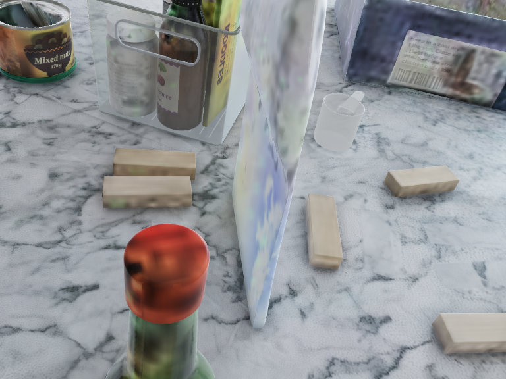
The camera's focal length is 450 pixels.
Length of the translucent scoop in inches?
2.6 inches
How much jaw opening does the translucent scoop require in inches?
1.8 inches
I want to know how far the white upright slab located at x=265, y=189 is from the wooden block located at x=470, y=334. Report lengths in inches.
7.5 inches
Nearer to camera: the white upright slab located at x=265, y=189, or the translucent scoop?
the white upright slab
